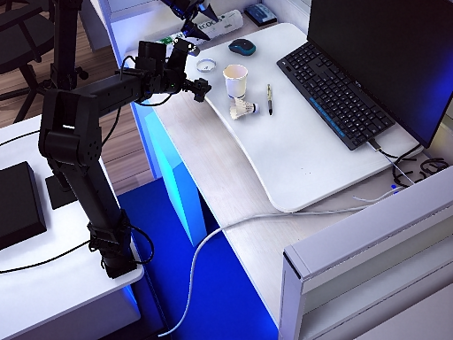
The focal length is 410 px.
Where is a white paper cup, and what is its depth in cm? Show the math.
Position in the image: (239, 83)
Endpoints: (225, 82), (245, 82)
Size in the image = 245 - 225 = 20 px
True size ≈ 5.8 cm
Depth = focal length × true size / size in the image = 410 × 5.8 / 20 = 118.9 cm
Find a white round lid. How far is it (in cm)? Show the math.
Position in the image: (204, 63)
Endpoints: (195, 65), (215, 65)
Size in the image = 215 - 195 = 20 px
True size ≈ 6.7 cm
Depth = focal length × true size / size in the image = 410 × 6.7 / 20 = 137.3 cm
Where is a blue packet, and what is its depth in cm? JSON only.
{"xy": [259, 14], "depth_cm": 159.8}
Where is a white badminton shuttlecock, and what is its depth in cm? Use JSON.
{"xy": [241, 111], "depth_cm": 117.7}
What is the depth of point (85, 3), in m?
2.62
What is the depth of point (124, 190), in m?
2.10
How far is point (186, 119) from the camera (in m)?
1.30
